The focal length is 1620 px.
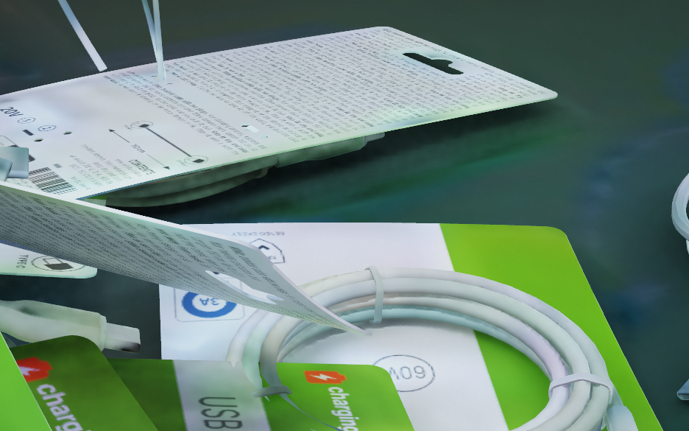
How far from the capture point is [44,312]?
0.308 m

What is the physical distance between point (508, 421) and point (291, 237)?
0.084 m

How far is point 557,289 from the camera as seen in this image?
0.377m

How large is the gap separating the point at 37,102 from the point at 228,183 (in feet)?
0.253

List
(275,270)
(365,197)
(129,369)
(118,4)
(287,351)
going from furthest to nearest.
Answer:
(118,4) → (365,197) → (287,351) → (129,369) → (275,270)

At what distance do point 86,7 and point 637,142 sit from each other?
0.262m

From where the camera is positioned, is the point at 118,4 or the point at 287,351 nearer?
the point at 287,351

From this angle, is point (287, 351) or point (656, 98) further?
point (656, 98)

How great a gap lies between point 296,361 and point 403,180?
125 millimetres

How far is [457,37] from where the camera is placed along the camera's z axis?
575 mm

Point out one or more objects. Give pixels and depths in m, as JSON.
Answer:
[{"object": "packaging card", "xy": [246, 90], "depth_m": 0.498}]

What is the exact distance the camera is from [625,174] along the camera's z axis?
454 mm

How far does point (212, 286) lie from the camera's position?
285 mm

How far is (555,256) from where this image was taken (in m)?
0.391

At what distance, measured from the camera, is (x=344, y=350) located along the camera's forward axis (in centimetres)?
35.1

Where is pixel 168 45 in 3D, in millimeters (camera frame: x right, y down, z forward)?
(-64, -62, 593)

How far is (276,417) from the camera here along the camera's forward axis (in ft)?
1.014

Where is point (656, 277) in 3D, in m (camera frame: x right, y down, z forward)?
(0.076, 0.015, 0.396)
